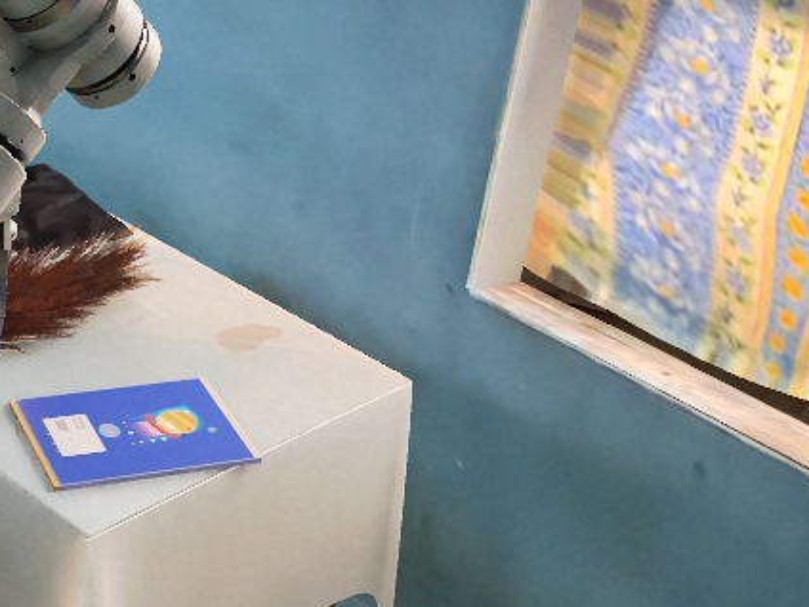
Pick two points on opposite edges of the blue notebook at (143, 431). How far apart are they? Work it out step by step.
Actual size ≈ 22.6 cm
Edges: (30, 446), (234, 419)
Apparent size = √((234 - 30)² + (446 - 419)²) = 206 px
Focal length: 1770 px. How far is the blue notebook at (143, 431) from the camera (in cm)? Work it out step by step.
Distance from the camera = focal length · actual size / apparent size = 1770 · 22.6 / 206 = 194.2 cm
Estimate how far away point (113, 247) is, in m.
2.099
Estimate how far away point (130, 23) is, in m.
1.357
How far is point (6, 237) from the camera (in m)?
1.768
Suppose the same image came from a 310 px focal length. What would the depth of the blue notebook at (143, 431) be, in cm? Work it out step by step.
Distance from the camera = focal length · actual size / apparent size = 310 · 22.6 / 206 = 34.0 cm
